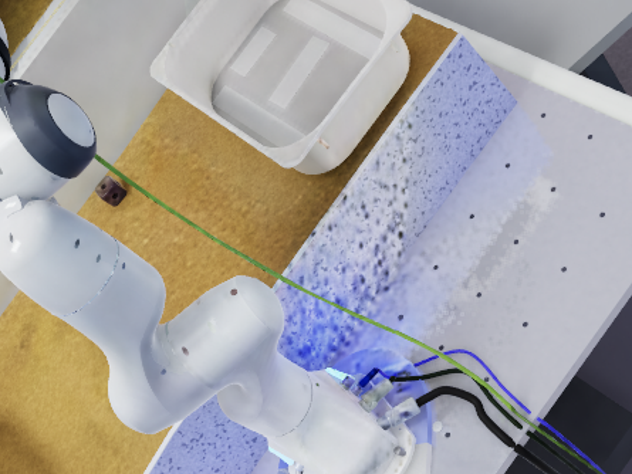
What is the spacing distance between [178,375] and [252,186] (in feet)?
1.457

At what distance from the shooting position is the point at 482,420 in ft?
4.755

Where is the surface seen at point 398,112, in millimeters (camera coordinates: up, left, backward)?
(182, -122, -1533)

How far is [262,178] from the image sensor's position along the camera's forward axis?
1.633m

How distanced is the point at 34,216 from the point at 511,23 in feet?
3.060

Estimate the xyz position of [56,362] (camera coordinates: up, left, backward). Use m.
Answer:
(-0.205, 0.419, -1.716)

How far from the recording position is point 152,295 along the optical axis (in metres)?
1.212

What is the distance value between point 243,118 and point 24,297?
0.499 meters

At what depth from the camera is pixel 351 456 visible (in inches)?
57.01

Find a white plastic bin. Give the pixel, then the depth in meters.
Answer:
(304,30), 1.717 meters

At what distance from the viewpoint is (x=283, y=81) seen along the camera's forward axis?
1.693 m

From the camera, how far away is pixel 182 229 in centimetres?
168.3

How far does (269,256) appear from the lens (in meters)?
1.556

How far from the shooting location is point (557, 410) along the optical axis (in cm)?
192.8
